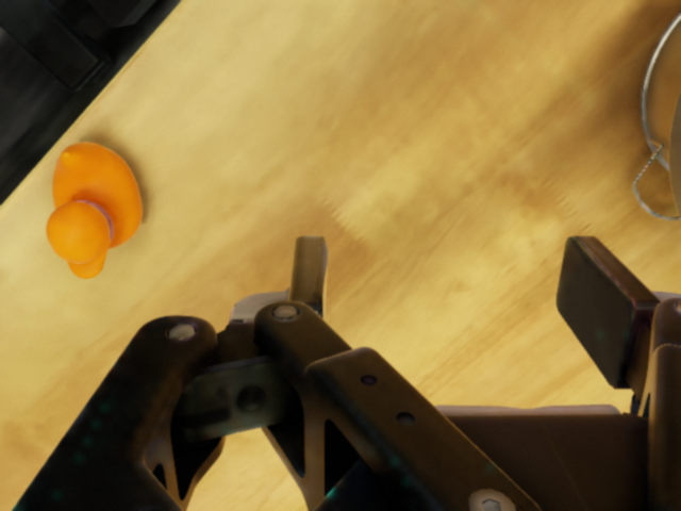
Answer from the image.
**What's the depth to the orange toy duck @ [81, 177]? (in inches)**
10.2 in

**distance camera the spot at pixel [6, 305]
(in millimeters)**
309 mm

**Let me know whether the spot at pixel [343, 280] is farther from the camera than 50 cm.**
no

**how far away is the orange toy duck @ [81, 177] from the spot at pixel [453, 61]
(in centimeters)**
16.4 cm

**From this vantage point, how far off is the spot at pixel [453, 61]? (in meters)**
0.271 m

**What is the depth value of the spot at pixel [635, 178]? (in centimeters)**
28.1 cm

